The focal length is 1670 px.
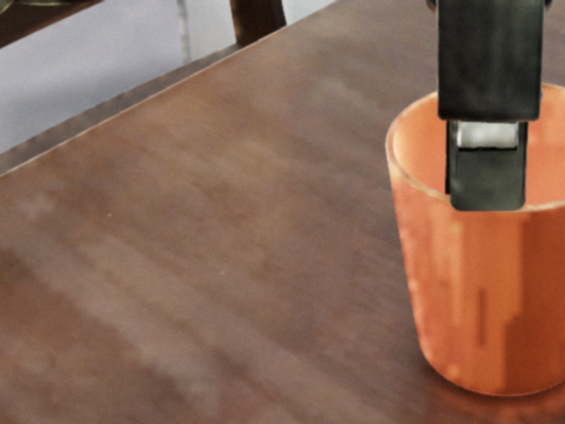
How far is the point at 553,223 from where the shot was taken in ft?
1.62

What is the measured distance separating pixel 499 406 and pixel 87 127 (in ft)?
1.02

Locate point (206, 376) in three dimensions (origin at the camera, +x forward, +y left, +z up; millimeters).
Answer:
(565, 26, -56)

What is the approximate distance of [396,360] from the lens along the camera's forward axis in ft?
1.86

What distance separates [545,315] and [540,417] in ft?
0.13

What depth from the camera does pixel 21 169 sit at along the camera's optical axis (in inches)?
26.83

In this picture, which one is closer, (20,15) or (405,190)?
(405,190)

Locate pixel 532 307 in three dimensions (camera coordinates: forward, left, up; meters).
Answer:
(0.515, -0.077, -0.030)

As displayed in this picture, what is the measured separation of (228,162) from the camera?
0.68 m

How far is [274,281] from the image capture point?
60.8cm

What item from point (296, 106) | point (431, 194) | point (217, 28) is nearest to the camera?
point (431, 194)

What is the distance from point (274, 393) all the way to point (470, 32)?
0.18m

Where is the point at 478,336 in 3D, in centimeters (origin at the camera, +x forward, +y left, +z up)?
(52.6, -6.2, -3.9)

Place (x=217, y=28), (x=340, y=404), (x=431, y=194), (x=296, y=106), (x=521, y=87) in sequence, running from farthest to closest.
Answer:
(x=217, y=28) → (x=296, y=106) → (x=340, y=404) → (x=431, y=194) → (x=521, y=87)

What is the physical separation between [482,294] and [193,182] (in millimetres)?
185

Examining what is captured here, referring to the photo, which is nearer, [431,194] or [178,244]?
[431,194]

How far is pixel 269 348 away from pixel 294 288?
0.04 metres

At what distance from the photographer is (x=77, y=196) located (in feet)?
2.17

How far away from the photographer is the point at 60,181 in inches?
26.45

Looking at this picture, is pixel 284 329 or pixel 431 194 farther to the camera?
pixel 284 329

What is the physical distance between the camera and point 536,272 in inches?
19.88

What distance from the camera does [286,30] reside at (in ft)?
2.52

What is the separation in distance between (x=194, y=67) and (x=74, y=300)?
249mm
